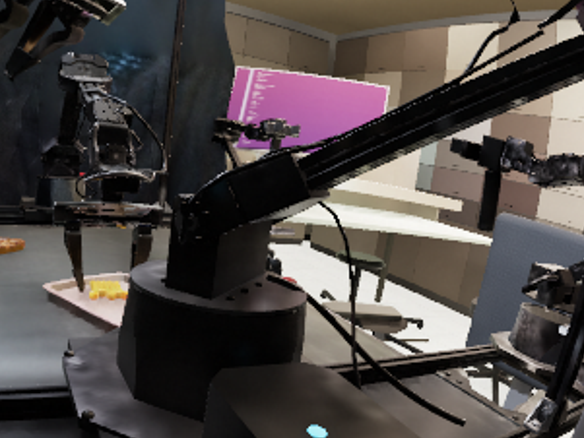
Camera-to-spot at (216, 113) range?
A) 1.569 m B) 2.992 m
A
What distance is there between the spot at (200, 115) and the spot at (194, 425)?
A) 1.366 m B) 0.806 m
A
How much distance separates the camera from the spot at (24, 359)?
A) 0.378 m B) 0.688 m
A
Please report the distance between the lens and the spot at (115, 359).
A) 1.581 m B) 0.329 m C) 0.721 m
B
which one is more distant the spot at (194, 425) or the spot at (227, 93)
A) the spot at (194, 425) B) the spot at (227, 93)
B
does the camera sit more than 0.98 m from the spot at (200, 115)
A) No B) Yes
B
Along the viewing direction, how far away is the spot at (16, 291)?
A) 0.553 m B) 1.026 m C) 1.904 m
A
